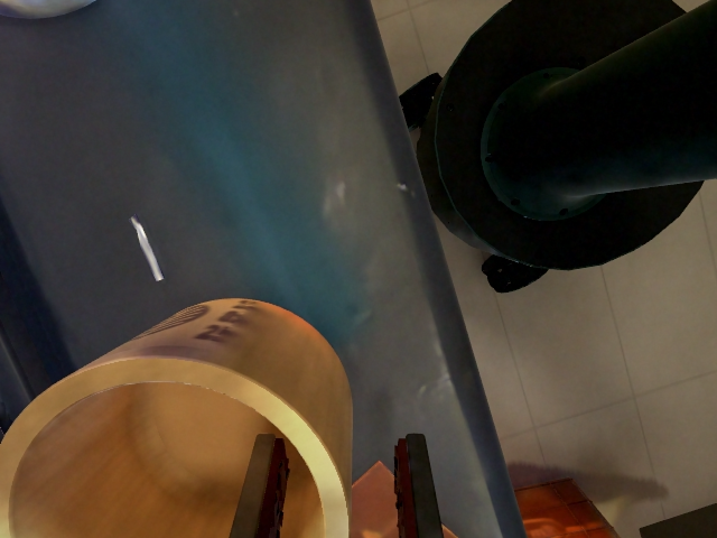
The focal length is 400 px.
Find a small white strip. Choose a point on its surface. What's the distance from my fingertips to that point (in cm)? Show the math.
Where the fingertips would meet: at (341, 453), depth: about 11.7 cm
Small white strip: at (149, 256), depth: about 14.8 cm
Ahead = object depth - fingertip depth = 14.8 - 11.7 = 3.1 cm
Right of the fingertips: about -7.3 cm
Down from the fingertips: about -5.9 cm
Total distance = sqrt(ahead^2 + right^2 + down^2) = sqrt(3.1^2 + (-7.3)^2 + (-5.9)^2) = 9.9 cm
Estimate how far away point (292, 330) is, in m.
0.13
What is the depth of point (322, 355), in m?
0.13
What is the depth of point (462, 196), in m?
0.69
